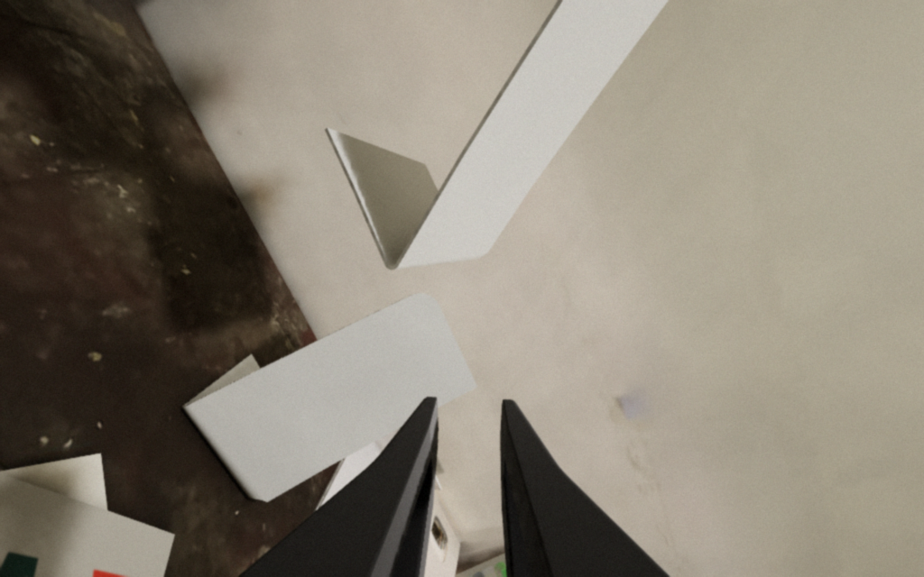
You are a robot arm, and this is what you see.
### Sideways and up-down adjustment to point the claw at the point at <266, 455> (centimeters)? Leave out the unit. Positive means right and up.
-16.2, -18.8

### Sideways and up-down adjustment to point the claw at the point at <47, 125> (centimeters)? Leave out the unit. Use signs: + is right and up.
-30.2, 4.8

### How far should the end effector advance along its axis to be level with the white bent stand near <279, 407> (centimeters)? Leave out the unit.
15.9

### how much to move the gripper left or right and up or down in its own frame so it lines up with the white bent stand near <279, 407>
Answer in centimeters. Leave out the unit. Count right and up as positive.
-15.2, -15.3

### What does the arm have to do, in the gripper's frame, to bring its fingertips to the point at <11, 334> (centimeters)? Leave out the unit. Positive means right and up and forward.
-25.9, -5.0, 10.3

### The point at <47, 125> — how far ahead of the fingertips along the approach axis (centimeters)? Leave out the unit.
21.8

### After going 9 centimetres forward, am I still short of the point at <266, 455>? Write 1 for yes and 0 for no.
1

